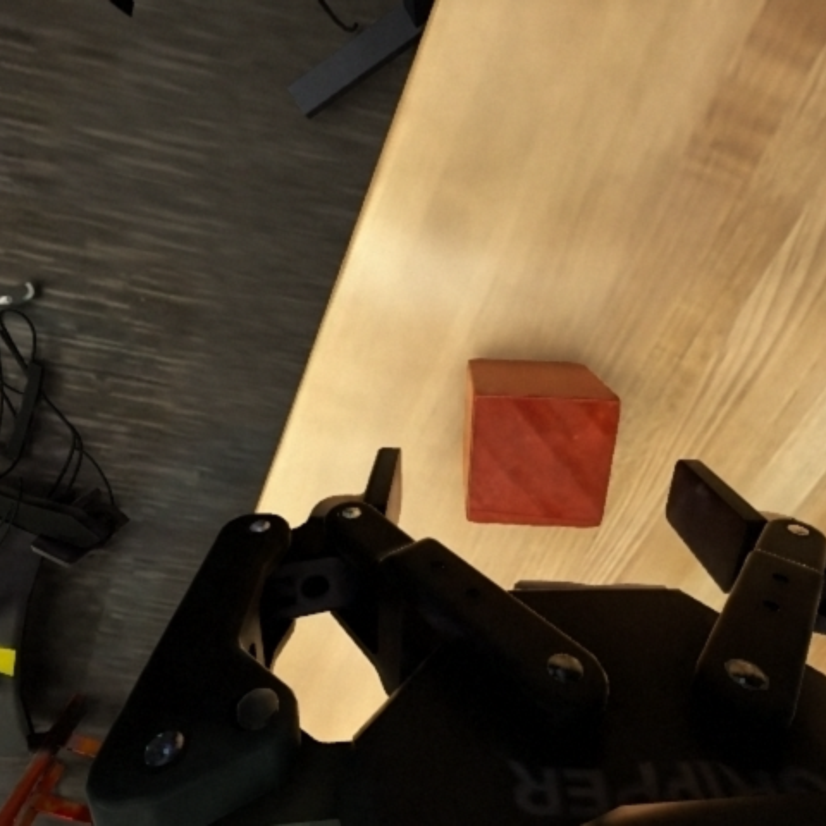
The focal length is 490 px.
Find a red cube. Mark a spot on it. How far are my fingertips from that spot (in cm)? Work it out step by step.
Where the fingertips would meet: pixel (530, 461), depth ≈ 16.8 cm
Red cube: pixel (532, 437), depth ≈ 16.6 cm
Forward = object depth - fingertip depth = 16.6 - 16.8 = -0.2 cm
Right of the fingertips ≈ 0.1 cm
Down from the fingertips ≈ -0.8 cm
Distance = √(forward² + right² + down²) = √((-0.2)² + 0.1² + (-0.8)²) = 0.8 cm
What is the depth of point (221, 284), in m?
1.17
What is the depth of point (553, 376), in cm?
18.5
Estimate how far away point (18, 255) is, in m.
1.15
